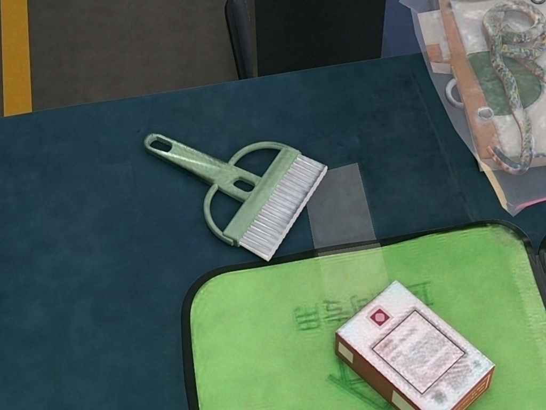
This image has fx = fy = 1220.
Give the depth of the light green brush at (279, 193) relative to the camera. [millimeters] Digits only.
1035
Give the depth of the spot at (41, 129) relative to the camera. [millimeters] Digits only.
1090
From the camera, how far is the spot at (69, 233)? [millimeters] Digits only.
1031
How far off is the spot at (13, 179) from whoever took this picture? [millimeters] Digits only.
1061
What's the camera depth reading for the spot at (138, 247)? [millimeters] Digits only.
1021
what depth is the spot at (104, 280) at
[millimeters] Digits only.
1005
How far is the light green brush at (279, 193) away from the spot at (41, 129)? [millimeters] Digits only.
226
